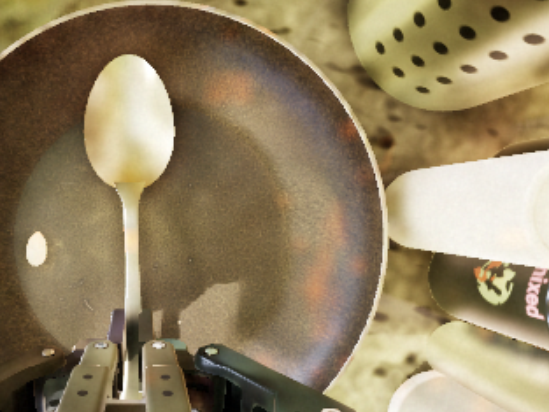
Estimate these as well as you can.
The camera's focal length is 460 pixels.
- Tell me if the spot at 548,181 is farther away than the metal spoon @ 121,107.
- Nope.
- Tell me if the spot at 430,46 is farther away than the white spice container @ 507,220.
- Yep.
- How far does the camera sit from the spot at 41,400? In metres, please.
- 0.134 metres.
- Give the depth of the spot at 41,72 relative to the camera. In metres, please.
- 0.192 metres.
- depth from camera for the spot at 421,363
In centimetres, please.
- 26.1 centimetres.
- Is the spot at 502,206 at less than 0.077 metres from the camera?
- Nope.
